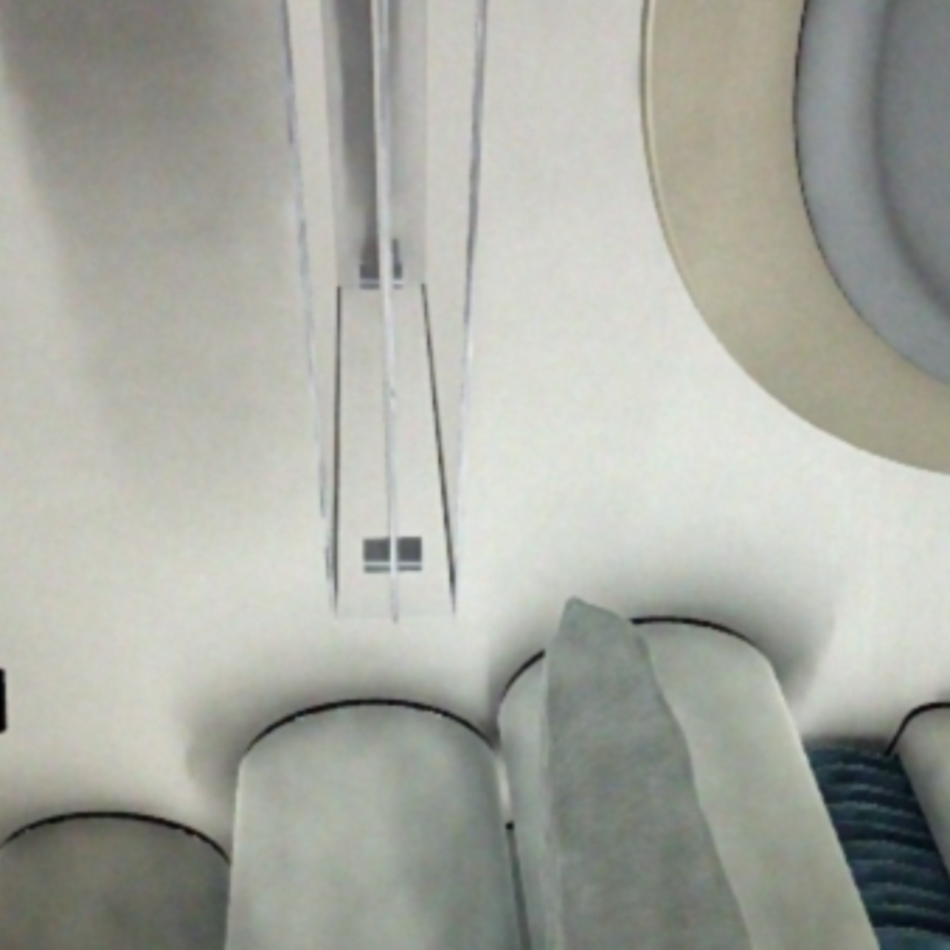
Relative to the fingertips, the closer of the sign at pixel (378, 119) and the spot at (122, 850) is the sign at pixel (378, 119).
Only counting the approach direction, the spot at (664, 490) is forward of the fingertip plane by 0.145 m.
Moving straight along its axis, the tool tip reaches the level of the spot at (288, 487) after 0.140 m.
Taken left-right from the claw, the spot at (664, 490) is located 0.095 m to the right.
